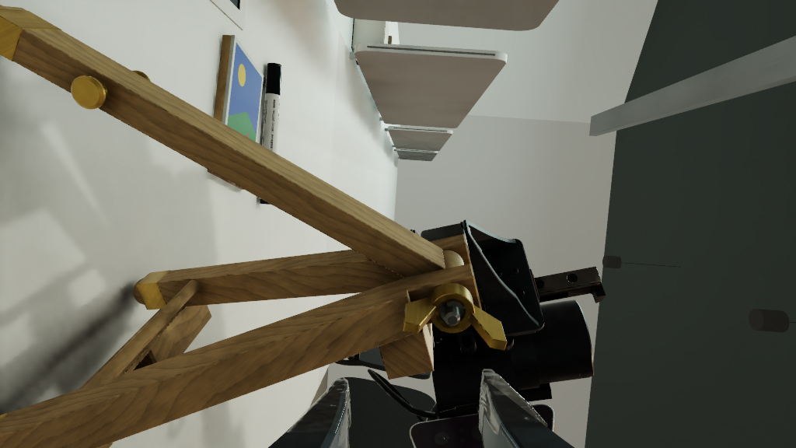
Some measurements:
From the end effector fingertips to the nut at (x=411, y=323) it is 25mm.
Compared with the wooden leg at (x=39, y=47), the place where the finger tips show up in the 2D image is lower.
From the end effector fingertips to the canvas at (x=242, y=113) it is 342mm.
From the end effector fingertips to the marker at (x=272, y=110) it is 420mm.
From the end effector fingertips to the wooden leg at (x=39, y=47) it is 169mm.
